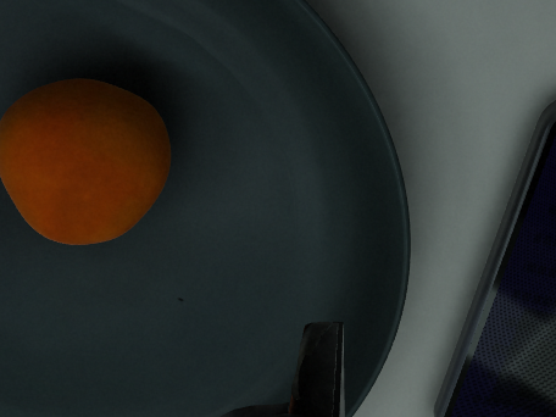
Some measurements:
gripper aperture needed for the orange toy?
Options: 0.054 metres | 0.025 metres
0.054 metres

